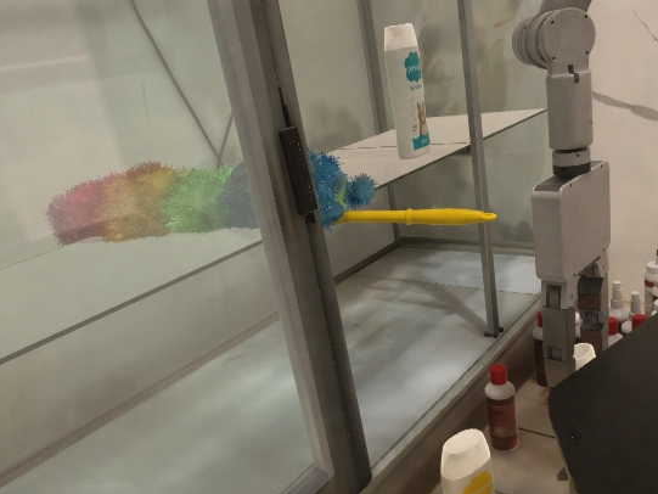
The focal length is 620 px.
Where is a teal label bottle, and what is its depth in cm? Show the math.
Position in the image: (397, 39)
Endpoints: (397, 24), (416, 158)
Size in the image = √((416 - 397)² + (158 - 24)²) = 135 px
Actual size ≈ 19.8 cm
Depth = focal length × actual size / size in the image = 620 × 19.8 / 135 = 90.9 cm
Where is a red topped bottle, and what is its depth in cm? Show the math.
Position in the image: (500, 439)
Endpoints: (487, 418), (516, 415)
Size in the image = √((516 - 487)² + (418 - 415)²) = 29 px
Actual size ≈ 4.7 cm
Depth = focal length × actual size / size in the image = 620 × 4.7 / 29 = 100.5 cm
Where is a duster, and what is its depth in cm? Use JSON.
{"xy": [339, 191], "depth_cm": 73.6}
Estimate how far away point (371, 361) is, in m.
1.14
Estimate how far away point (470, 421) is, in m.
1.03
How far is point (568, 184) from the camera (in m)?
0.75
